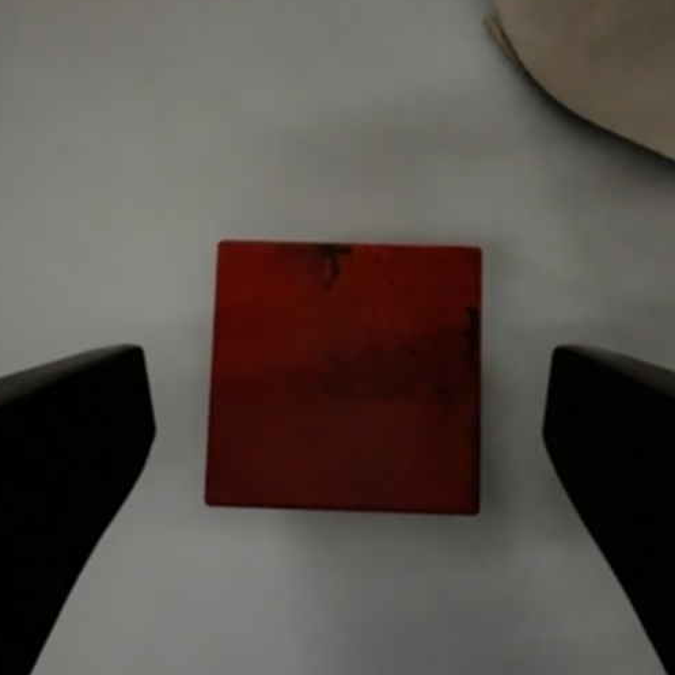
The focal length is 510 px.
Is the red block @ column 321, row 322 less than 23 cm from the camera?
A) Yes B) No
A

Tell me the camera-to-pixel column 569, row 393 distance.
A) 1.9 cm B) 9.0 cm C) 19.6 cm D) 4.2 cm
B

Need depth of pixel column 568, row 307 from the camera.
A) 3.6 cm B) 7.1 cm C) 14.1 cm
C

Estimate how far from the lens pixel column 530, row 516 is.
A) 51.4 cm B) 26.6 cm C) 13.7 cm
C

